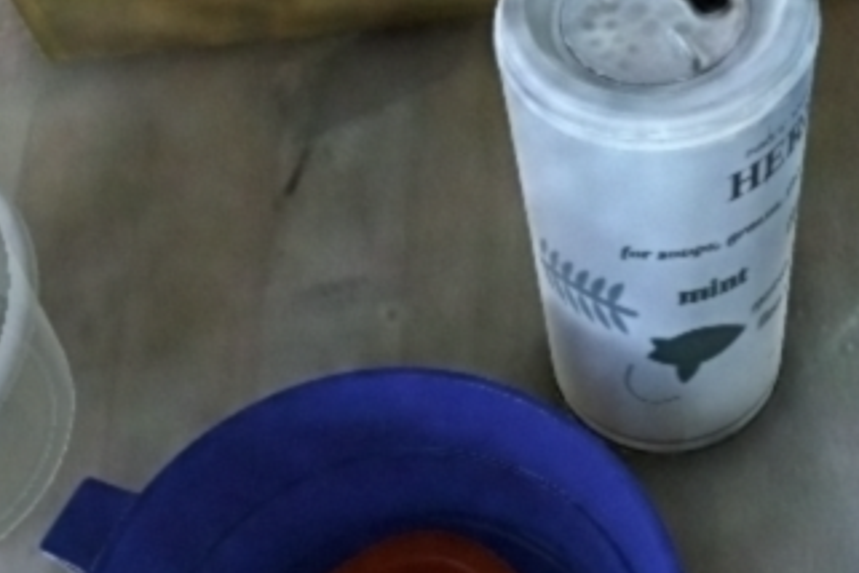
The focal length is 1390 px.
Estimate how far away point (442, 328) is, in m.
0.32
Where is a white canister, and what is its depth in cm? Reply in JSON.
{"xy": [608, 87], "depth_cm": 20.7}
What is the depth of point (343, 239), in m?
0.33
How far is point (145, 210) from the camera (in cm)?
34.0
